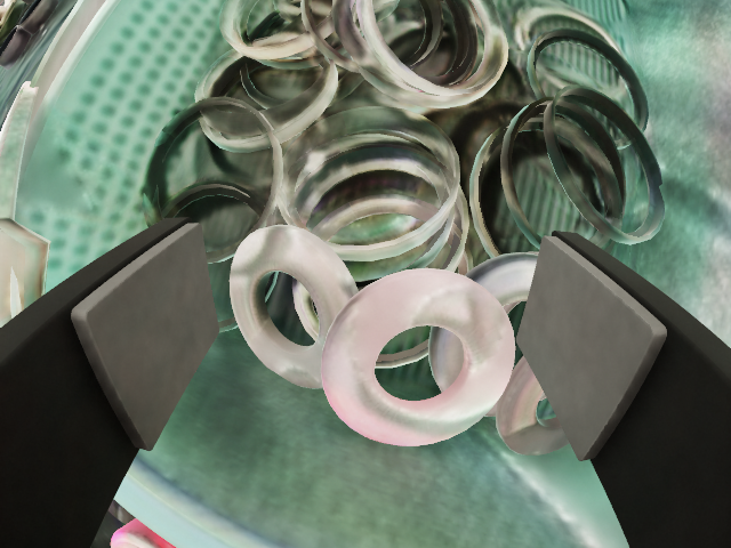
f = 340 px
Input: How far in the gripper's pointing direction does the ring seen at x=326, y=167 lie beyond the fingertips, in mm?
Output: 75 mm
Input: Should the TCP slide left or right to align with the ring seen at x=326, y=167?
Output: left
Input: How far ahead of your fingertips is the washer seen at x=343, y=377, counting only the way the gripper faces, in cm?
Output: 1.1 cm
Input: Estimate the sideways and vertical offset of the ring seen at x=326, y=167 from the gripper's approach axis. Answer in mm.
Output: left by 18 mm, up by 15 mm
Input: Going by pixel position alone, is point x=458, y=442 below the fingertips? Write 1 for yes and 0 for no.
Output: 1
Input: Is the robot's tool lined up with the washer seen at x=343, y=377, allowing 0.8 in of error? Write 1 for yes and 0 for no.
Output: 0
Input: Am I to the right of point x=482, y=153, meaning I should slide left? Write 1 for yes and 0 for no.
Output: 0
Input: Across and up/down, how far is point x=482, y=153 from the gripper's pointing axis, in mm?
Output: right by 39 mm, up by 23 mm
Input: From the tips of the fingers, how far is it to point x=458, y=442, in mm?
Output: 78 mm
